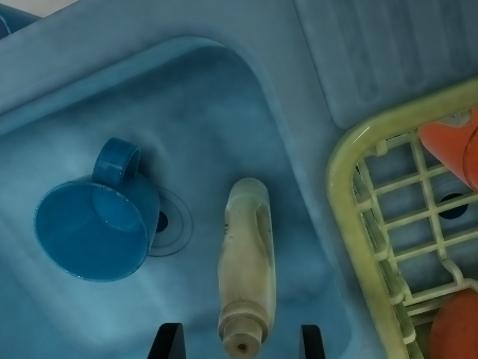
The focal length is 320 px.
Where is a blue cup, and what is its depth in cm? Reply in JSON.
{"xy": [109, 208], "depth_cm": 20.2}
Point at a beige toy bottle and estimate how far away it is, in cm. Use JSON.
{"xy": [241, 329], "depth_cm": 11.5}
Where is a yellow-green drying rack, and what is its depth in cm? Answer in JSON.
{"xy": [358, 146], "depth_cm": 11.6}
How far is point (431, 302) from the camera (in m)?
0.19
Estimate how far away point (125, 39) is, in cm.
11.2
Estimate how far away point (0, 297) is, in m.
0.20
